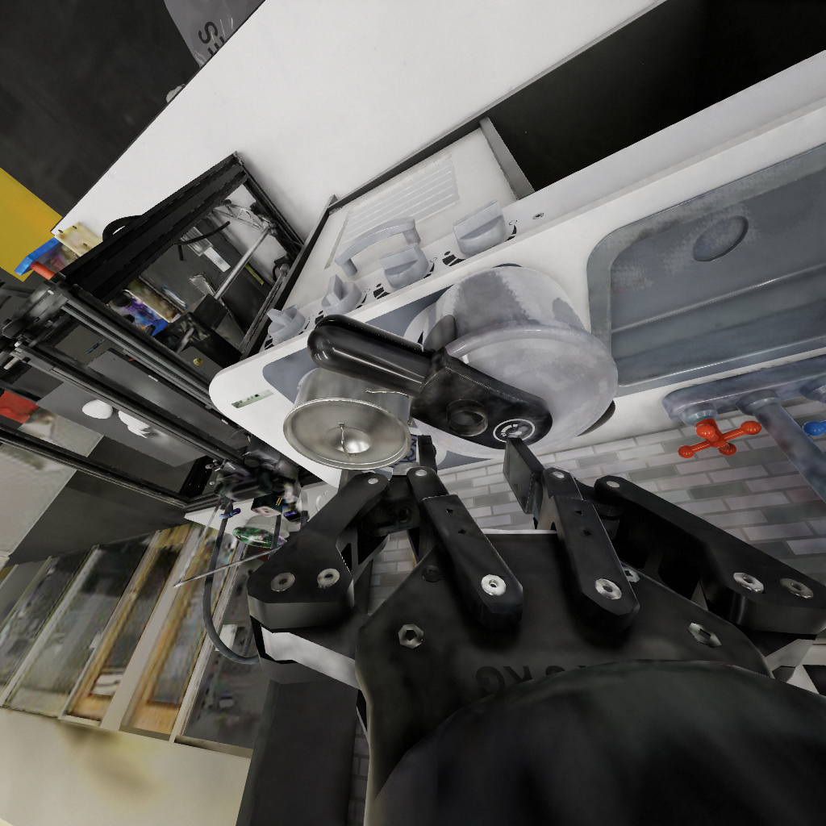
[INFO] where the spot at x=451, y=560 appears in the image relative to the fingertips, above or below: Below
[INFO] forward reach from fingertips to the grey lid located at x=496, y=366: 2 centimetres
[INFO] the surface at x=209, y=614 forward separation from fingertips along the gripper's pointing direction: 15 centimetres
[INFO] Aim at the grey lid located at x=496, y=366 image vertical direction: Up
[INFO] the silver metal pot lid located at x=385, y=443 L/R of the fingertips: Left
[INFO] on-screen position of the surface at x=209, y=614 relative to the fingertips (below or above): Below
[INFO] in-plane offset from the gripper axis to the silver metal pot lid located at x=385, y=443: 5 centimetres left, 5 centimetres down
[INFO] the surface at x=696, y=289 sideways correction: 25 centimetres right
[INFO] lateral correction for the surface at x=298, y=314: 15 centimetres left
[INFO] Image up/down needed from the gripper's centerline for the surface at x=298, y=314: Up
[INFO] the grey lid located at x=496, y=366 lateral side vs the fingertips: Right
